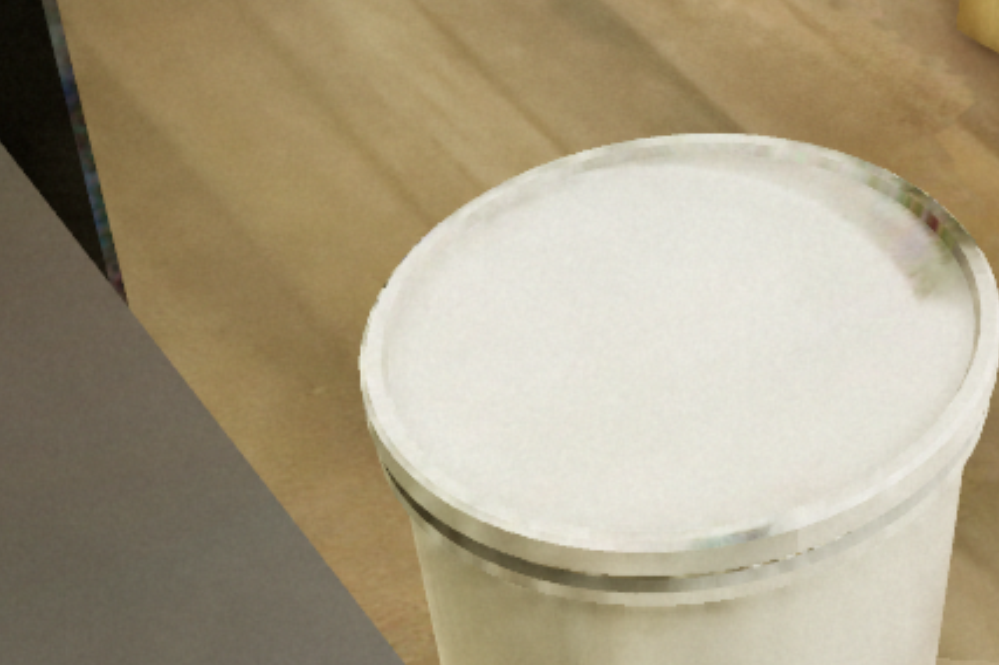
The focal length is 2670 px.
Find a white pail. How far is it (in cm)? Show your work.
Location: (780, 403)
Opposite edges: (425, 595), (980, 435)
Apparent span = √((980 - 425)² + (595 - 435)²) = 578 px
True span ≈ 19.1 cm
Distance from the camera = focal length · true span / apparent span = 2670 · 19.1 / 578 = 88.2 cm
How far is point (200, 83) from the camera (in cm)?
130.7
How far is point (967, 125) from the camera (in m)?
1.287
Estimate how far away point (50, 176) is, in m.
0.995
